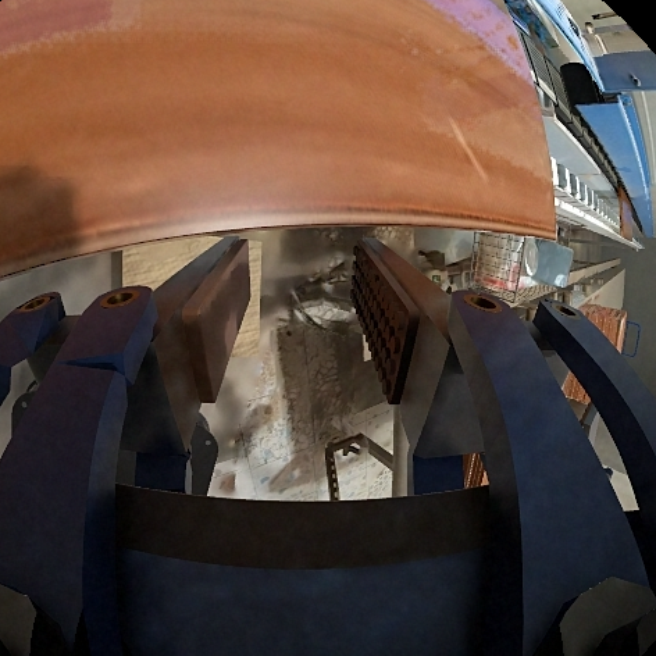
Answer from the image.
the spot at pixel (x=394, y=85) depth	81mm
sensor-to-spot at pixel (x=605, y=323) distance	883mm
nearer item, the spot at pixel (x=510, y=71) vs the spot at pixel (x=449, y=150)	the spot at pixel (x=449, y=150)
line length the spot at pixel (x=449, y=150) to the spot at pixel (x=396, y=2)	68mm
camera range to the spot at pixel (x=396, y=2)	75mm
